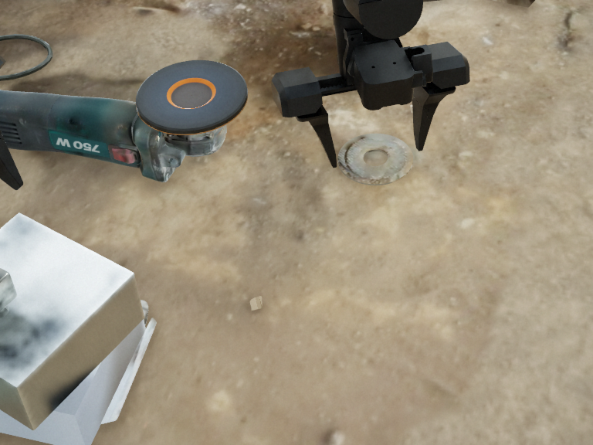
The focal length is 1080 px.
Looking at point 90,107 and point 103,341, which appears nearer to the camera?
point 103,341

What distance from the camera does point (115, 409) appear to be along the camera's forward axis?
89.6 centimetres

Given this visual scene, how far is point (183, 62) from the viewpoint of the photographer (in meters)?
1.07

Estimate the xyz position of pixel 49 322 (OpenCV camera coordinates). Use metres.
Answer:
(-0.189, 0.076, 0.827)

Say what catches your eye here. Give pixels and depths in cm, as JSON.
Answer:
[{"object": "grinder power cord", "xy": [49, 52], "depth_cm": 125.1}, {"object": "grey worn disc", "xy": [404, 159], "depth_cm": 109.9}, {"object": "green angle grinder", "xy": [164, 106], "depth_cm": 102.6}]

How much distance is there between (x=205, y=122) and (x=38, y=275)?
0.23 m

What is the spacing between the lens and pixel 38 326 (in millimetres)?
824

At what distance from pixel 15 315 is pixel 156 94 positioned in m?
0.29

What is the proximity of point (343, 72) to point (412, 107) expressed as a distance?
0.351 ft

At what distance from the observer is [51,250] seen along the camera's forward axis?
0.88 meters

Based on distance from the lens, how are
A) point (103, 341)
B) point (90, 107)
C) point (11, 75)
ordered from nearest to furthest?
point (103, 341), point (90, 107), point (11, 75)

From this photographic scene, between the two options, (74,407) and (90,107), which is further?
(90,107)

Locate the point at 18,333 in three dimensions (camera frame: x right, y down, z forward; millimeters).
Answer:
(-211, 84, 821)

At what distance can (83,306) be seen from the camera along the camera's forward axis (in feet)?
2.74

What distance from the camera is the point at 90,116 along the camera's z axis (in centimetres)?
107.9

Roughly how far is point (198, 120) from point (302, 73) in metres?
0.12

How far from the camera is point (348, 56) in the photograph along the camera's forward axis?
1.01 meters

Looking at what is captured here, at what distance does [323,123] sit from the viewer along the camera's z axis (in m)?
1.04
